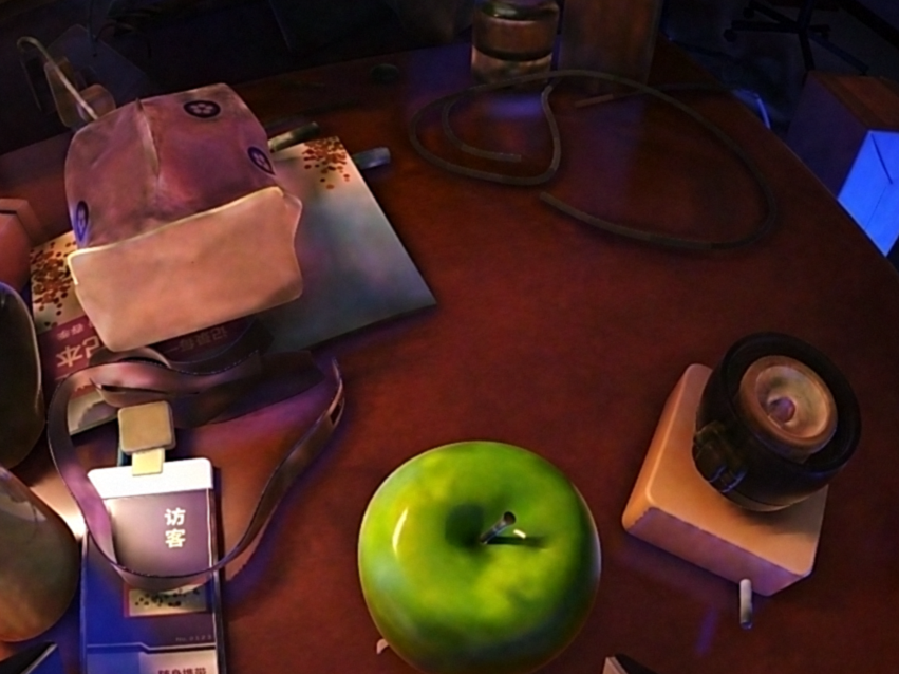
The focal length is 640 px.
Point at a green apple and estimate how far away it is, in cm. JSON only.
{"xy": [465, 524], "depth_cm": 18.8}
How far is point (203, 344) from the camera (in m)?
0.307
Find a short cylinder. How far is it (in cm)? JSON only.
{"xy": [508, 16], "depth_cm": 38.4}
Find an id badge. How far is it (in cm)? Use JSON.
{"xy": [143, 640], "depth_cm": 22.6}
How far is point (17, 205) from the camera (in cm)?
33.7
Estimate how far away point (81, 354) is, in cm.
30.7
